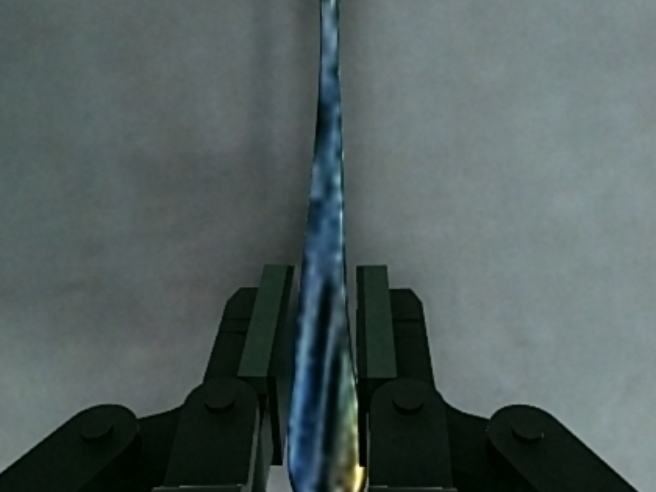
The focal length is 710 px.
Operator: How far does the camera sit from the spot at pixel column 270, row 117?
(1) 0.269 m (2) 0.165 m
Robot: (2)
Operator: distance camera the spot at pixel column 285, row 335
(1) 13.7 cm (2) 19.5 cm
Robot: (1)
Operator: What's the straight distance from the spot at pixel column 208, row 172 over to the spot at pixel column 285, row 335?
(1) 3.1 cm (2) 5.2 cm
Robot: (2)
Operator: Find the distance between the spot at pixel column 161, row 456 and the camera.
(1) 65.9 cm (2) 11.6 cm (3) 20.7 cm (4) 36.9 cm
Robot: (2)
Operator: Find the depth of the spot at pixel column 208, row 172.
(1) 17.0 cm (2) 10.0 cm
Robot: (1)
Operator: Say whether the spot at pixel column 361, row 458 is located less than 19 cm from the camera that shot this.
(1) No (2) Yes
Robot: (2)
